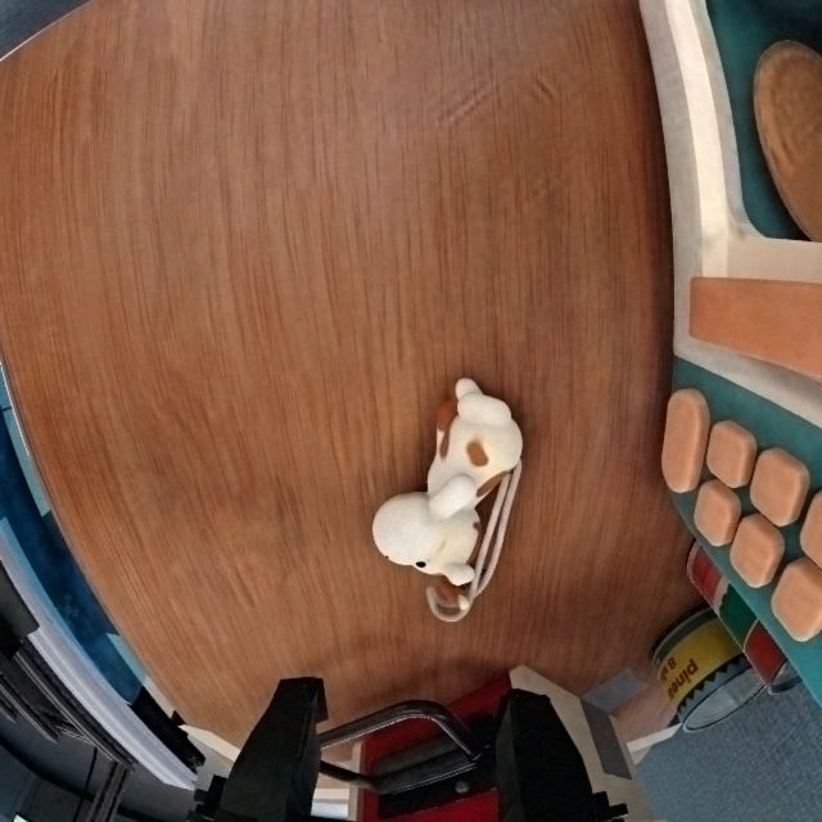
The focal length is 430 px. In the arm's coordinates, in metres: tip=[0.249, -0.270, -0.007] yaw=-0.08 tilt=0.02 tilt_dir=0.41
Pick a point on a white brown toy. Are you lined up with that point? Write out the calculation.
White brown toy: pixel (412, 533)
Where the gripper would land: (407, 552)
Gap right in the image ≈ 0.001 m
Gap up in the image ≈ 0.029 m
Image right, in the arm's axes = (cos(yaw), sin(yaw)) = (cos(-0.08), sin(-0.08)) = (0.997, -0.080)
Image up, in the arm's axes = (-sin(yaw), cos(yaw)) = (0.080, 0.997)
Move = gap right * image right + gap up * image up = 0.001 * (0.997, -0.080) + 0.029 * (0.080, 0.997) = (0.003, 0.029) m
Goal = tip + move = (0.249, -0.270) + (0.003, 0.029) = (0.252, -0.241) m
Distance to move = sqrt(0.003^2 + 0.029^2) = 0.029 m
Lined up (within 0.02 m)? 0.029 >= 0.02, so no
